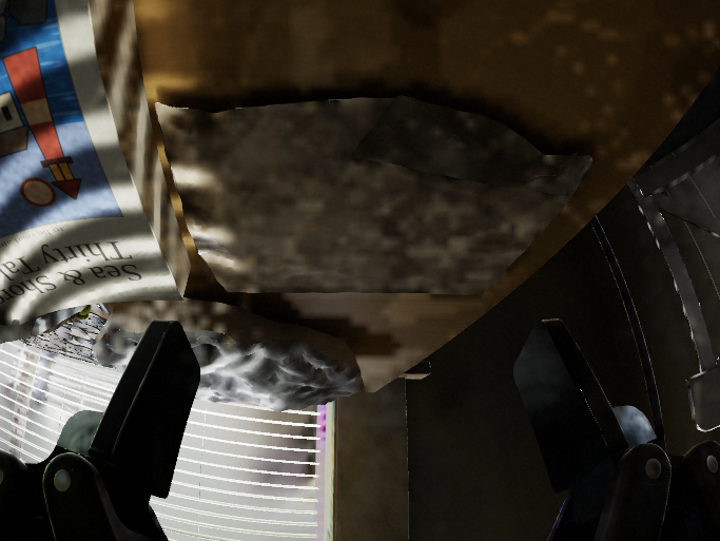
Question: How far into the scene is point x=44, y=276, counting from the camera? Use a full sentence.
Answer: In this image, the depth of point x=44, y=276 is roughly 10.7 cm.

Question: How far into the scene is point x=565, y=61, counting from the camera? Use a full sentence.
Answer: In this image, the depth of point x=565, y=61 is roughly 7.4 cm.

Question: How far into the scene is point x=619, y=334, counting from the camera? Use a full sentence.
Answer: In this image, the depth of point x=619, y=334 is roughly 70.2 cm.

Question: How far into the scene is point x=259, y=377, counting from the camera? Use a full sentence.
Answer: In this image, the depth of point x=259, y=377 is roughly 24.2 cm.

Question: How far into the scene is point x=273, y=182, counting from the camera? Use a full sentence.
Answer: In this image, the depth of point x=273, y=182 is roughly 11.3 cm.

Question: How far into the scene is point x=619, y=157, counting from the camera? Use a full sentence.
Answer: In this image, the depth of point x=619, y=157 is roughly 10.4 cm.

